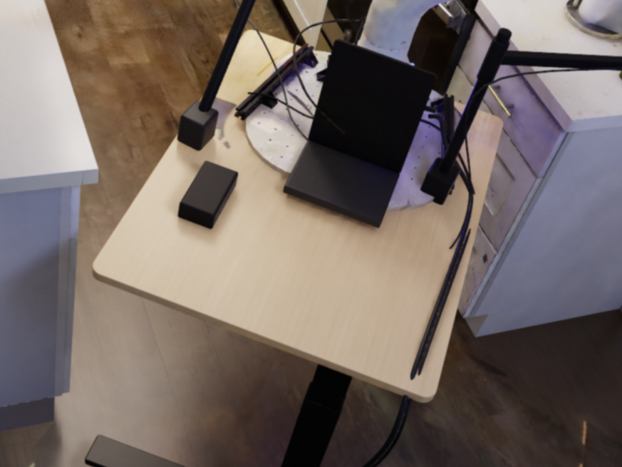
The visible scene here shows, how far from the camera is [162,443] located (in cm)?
249.2

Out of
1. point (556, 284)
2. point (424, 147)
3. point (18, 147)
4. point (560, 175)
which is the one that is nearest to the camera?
point (18, 147)

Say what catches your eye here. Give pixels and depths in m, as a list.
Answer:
- paper towel holder (588, 30): 2.521 m
- laptop (359, 190): 2.035 m
- black cable (464, 246): 2.026 m
- power brick (209, 200): 1.908 m

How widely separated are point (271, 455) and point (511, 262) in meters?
0.848

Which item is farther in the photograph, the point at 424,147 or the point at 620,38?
the point at 620,38

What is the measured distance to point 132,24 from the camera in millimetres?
3659

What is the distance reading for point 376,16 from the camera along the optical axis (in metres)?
2.085

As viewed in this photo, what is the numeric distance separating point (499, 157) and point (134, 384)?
3.782 ft

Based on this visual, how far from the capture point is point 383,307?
1868 mm

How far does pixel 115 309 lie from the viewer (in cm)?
274.9

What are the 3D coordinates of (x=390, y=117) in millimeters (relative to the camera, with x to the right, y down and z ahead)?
(165, -239, 2007)

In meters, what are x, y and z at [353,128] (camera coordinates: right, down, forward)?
(0.089, -0.222, 2.054)

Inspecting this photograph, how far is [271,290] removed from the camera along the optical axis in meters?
1.838

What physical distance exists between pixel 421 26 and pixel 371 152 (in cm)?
86.3

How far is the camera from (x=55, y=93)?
1947mm

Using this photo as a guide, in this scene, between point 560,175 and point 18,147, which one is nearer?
point 18,147

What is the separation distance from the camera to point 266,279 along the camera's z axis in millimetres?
1854

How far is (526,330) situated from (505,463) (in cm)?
50.2
